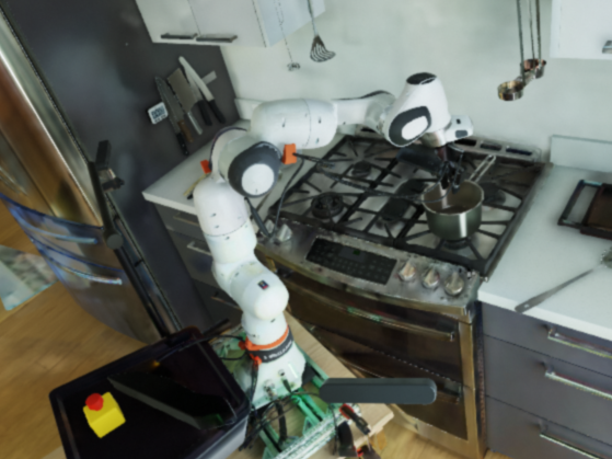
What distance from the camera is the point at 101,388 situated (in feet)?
4.760

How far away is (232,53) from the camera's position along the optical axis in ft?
7.762

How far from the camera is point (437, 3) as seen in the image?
5.484 feet

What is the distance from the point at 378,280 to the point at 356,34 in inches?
36.84

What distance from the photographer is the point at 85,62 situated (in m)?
1.934

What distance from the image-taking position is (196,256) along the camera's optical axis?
2.370 metres

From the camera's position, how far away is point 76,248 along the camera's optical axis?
2398mm

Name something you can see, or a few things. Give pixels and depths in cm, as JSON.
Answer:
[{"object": "silver pot", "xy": [452, 219], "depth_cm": 145.8}, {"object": "cabinet door", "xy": [175, 23], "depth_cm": 196.5}]

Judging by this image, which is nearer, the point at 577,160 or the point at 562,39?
the point at 562,39

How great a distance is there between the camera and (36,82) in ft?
6.030

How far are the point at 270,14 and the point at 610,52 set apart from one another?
101.9cm

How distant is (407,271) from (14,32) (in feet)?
4.767

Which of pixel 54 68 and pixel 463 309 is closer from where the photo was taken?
pixel 463 309

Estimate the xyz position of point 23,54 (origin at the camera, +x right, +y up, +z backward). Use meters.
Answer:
(-0.929, 0.577, -1.786)

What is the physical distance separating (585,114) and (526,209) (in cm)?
34.9

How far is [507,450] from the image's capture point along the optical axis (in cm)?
186.8

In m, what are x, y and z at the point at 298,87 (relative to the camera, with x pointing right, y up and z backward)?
(-0.031, 0.600, -2.256)
